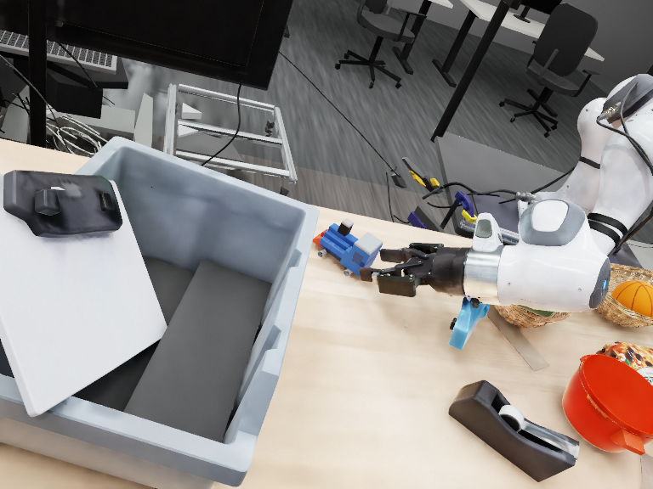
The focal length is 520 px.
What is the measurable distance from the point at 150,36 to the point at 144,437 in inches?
54.84

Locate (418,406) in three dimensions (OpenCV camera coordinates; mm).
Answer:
(126, 222, 717)

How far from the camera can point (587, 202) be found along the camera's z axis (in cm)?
133.4

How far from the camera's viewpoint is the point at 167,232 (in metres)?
0.717

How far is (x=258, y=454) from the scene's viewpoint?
58.6cm

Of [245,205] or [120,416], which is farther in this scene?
[245,205]

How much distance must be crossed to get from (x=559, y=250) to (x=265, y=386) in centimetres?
45.5

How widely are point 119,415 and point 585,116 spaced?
1231 millimetres

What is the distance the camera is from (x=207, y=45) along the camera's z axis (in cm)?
158.6

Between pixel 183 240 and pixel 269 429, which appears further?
pixel 183 240

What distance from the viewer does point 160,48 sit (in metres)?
1.591

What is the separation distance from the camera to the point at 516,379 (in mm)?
825

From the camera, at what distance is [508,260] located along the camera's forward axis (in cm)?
72.1

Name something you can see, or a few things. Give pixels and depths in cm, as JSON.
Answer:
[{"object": "blue toy brick train", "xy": [343, 250], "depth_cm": 87.0}, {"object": "red bowl", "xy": [593, 405], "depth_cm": 72.6}, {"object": "flat strip", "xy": [534, 359], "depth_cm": 87.5}, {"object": "black tape dispenser", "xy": [513, 434], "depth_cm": 67.5}]

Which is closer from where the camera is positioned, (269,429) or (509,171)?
(269,429)

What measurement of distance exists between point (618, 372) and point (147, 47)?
148.5cm

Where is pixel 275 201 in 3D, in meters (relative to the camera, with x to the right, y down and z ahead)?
(-0.065, -0.055, 0.671)

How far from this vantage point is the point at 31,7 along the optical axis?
4.618 ft
